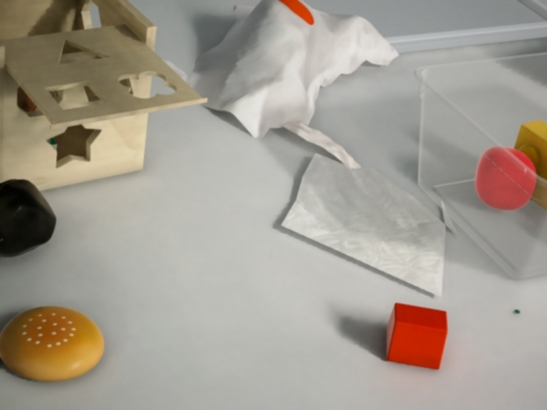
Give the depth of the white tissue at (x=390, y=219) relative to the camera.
982mm.
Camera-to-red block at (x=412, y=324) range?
817mm.
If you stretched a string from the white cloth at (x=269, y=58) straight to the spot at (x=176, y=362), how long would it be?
417mm.
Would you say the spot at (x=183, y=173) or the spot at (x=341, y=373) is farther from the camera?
The spot at (x=183, y=173).
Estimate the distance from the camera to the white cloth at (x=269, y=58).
1113mm.
